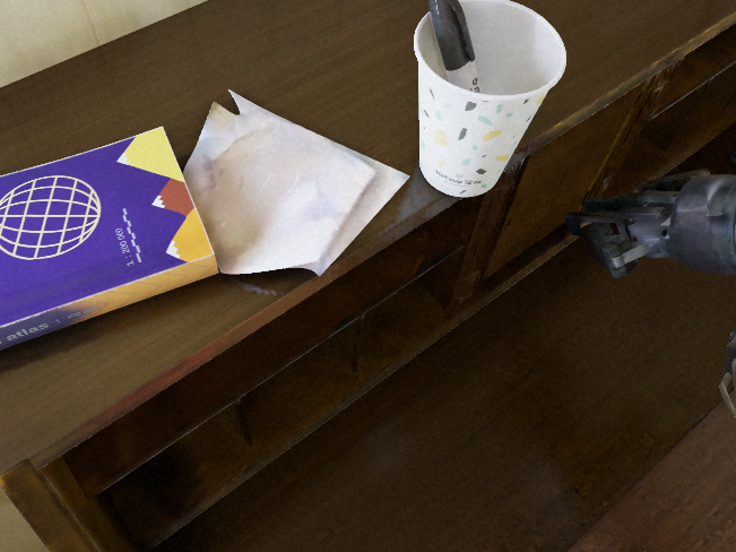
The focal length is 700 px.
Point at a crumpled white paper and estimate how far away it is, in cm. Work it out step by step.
Location: (293, 173)
Edges: (187, 162), (351, 241)
Size in pixels = sqrt((351 - 187)^2 + (241 - 162)^2) = 182 px
Physical size: about 12.6 cm
Distance from the camera = focal length * physical size / size in pixels = 700 * 12.6 / 182 = 48.5 cm
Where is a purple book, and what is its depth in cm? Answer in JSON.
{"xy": [106, 246], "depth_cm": 41.7}
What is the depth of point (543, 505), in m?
0.64
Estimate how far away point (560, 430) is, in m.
0.67
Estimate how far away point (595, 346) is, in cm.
72.4
